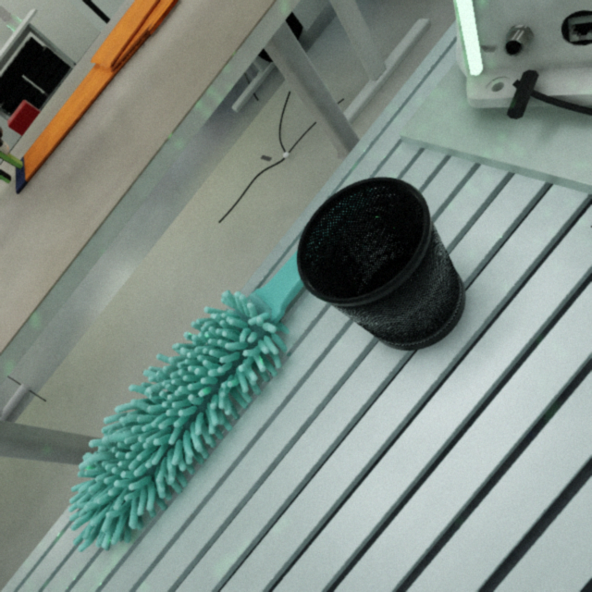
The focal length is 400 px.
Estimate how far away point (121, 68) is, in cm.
56.4
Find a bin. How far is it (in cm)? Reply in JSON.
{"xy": [401, 318], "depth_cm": 24.4}
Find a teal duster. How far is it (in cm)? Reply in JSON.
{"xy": [207, 378], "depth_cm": 34.1}
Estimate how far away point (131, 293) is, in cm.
201.9
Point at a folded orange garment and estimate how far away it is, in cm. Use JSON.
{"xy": [132, 38], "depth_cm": 55.8}
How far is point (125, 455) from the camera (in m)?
0.36
